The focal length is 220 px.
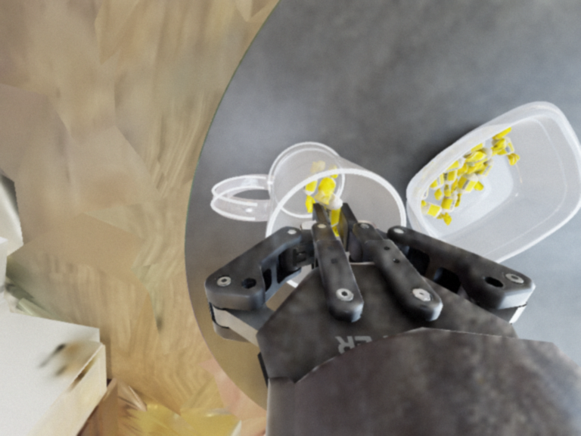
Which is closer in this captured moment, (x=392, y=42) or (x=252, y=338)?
(x=252, y=338)

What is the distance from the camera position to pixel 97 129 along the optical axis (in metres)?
0.928

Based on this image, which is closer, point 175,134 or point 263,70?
point 263,70

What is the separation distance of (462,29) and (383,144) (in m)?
0.128

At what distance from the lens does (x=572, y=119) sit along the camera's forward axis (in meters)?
0.263

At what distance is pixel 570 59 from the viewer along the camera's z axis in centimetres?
23.8

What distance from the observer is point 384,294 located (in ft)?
0.268

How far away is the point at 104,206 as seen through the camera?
1063 millimetres

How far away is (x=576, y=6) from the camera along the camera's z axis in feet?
0.722

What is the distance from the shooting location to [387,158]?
275mm

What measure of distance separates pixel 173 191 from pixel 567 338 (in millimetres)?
1302

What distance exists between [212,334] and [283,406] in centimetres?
40.5

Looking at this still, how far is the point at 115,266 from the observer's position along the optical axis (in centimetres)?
119.9

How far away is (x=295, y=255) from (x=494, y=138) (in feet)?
0.978

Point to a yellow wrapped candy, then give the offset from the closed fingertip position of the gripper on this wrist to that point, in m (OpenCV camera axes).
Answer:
(515,157), offset (0.241, -0.070, 0.092)

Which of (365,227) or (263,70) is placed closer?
(365,227)

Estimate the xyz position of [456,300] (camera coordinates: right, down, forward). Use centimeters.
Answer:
(6.0, 3.0, 8.0)

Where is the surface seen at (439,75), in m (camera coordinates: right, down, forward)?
(0.163, -0.156, 0.241)

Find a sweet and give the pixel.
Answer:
(464,184)
